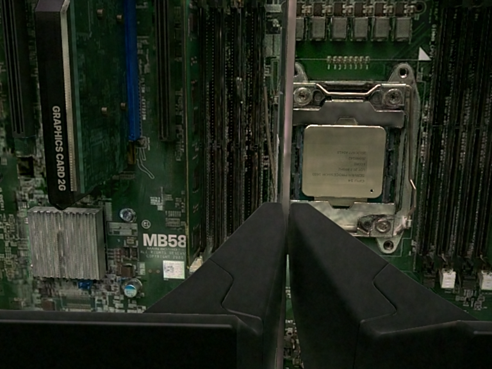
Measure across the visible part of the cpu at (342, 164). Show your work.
Actual size ~ 4.9 cm
Opposite edges: (340, 207), (345, 117)
Apparent size = sqrt((345 - 340)**2 + (207 - 117)**2) = 90 px
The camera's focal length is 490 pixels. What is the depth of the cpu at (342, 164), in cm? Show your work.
Distance = focal length * actual size / apparent size = 490 * 4.9 / 90 = 26.7 cm
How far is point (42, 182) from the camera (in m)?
0.29
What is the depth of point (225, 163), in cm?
27.6
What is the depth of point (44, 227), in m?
0.28
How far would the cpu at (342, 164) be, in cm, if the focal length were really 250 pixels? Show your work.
Distance = focal length * actual size / apparent size = 250 * 4.9 / 90 = 13.6 cm
